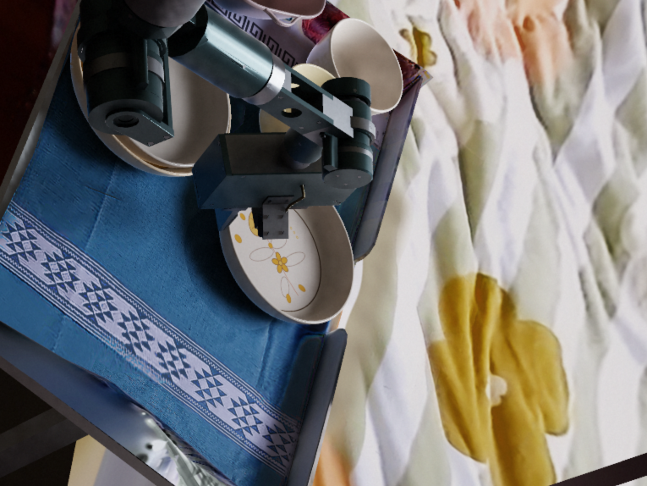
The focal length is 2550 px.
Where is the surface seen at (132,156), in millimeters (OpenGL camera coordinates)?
(-190, 86, -2538)

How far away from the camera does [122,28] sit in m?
1.991

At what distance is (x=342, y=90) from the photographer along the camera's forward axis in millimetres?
2302

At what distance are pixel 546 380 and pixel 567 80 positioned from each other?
0.492 meters

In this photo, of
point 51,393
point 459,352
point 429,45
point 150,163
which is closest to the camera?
point 51,393

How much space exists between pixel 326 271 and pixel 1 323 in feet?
1.685

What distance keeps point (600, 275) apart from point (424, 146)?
0.342m

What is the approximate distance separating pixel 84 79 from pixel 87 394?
475 mm

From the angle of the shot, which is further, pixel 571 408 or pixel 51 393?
pixel 571 408

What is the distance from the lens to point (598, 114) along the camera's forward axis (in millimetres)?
3504

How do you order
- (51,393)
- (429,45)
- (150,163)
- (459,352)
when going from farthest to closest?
1. (429,45)
2. (459,352)
3. (150,163)
4. (51,393)

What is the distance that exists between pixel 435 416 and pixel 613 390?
0.375m

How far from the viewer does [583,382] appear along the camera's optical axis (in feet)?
10.771

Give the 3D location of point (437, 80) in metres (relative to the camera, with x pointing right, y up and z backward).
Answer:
(0.149, 0.211, -3.324)

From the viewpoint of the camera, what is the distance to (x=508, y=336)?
320.5 centimetres

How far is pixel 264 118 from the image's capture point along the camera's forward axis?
107.17 inches

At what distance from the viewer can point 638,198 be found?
349.1 cm

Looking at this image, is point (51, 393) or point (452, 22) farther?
point (452, 22)

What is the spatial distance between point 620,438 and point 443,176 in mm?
411

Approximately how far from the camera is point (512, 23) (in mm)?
3498

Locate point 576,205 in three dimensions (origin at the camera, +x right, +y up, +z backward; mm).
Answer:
(340, 51, -3427)

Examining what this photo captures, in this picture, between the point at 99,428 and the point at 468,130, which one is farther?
the point at 468,130

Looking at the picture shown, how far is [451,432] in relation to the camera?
306.0 centimetres
